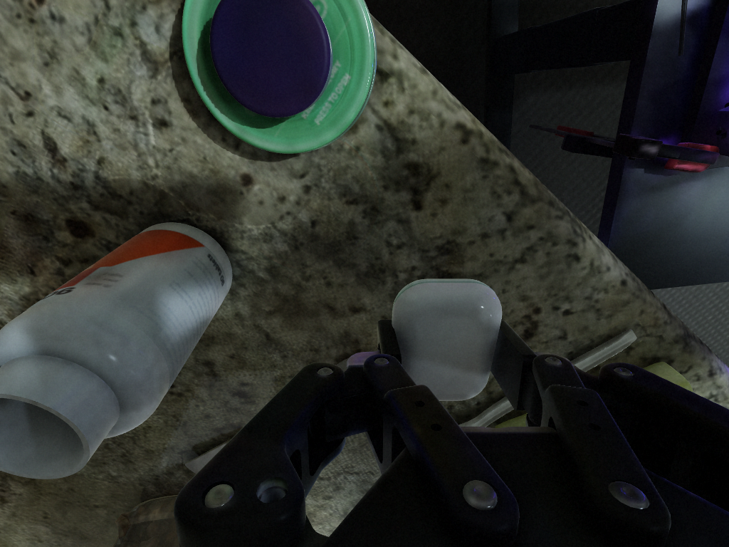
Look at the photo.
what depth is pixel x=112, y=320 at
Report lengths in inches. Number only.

4.3

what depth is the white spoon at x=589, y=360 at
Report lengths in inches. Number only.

8.6

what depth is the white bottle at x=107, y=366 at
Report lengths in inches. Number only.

4.1

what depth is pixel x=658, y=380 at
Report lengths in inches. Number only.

4.1

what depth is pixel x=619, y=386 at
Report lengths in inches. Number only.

4.1

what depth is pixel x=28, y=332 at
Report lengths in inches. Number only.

3.9

